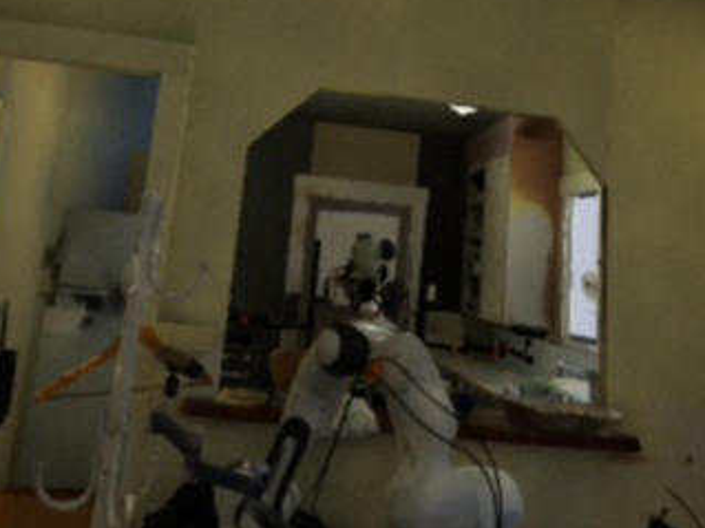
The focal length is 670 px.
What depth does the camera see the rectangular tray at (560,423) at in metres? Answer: 2.00m
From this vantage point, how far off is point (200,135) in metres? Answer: 1.96m
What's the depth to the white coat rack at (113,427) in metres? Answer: 1.44m
